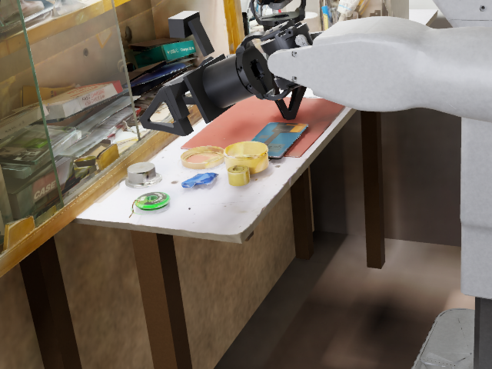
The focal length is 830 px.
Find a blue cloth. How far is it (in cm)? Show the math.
Location: (207, 181)
Edge pixels: (180, 183), (215, 177)
Span in the image = sqrt((215 - 180)^2 + (183 - 177)^2) = 36 px
Physical span ≈ 5.0 cm
Depth = focal length * physical span / span in the image = 830 * 5.0 / 36 = 115.3 cm
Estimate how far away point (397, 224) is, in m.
2.367
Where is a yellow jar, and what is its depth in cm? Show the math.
Location: (250, 152)
Edge pixels: (224, 157), (268, 157)
Span in the image = 268 - 224 = 44 px
Physical span ≈ 6.1 cm
Depth = focal length * physical span / span in the image = 830 * 6.1 / 44 = 115.1 cm
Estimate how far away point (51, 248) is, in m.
1.234
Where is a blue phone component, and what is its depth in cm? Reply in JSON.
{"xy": [285, 133], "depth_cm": 126.6}
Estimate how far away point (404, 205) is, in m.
2.332
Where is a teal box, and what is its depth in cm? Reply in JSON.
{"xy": [187, 48], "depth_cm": 154.1}
